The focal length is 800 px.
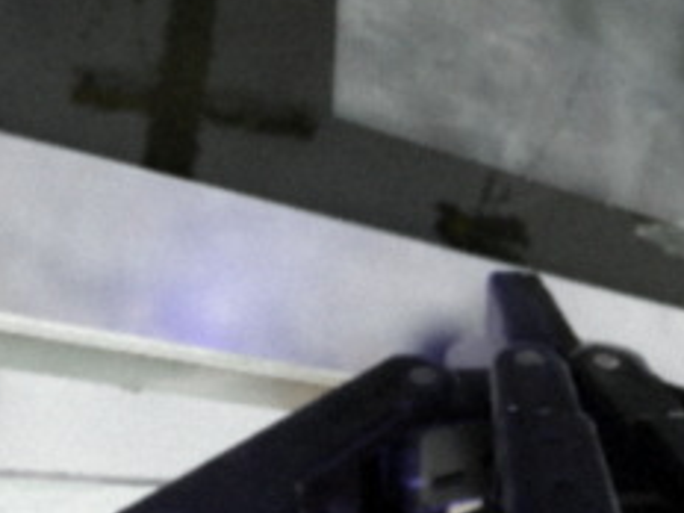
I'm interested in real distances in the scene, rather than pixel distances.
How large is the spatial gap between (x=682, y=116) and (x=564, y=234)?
85 millimetres

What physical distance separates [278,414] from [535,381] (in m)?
0.170

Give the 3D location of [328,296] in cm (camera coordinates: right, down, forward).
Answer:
(-0.3, 0.8, 16.6)

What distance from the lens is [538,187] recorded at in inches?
8.52

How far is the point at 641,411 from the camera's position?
113 mm

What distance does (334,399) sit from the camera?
115mm

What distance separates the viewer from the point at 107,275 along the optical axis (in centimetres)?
14.7

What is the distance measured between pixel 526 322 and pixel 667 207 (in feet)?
0.382

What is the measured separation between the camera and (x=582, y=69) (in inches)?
9.74

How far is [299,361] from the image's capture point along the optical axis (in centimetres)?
15.7

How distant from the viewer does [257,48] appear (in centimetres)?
19.0

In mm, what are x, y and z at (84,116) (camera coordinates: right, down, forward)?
(-51, -28, 160)

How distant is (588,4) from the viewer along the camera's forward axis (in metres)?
0.263

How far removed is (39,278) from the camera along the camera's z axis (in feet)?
0.464

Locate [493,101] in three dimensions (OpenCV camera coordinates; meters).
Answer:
(0.043, -0.043, 0.223)
